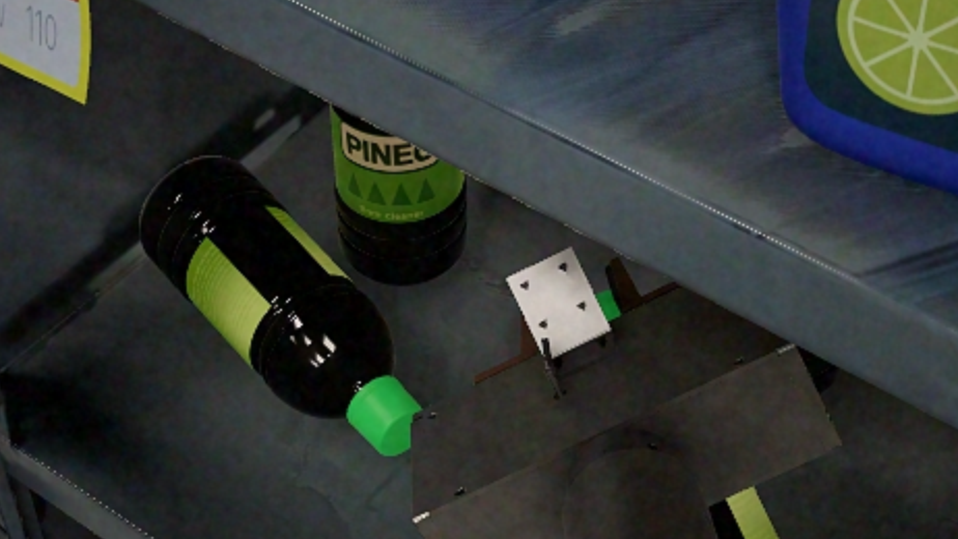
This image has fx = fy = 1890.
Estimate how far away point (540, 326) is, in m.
0.705
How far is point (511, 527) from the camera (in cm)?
65.7
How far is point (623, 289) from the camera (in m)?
0.756
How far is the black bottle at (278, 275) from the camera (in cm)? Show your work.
True size ≈ 6.4 cm
Edges: (219, 331), (314, 242)
Apparent size = √((314 − 219)² + (331 − 242)²) = 130 px
Depth = focal length × true size ÷ apparent size = 1890 × 6.4 ÷ 130 = 93.0 cm
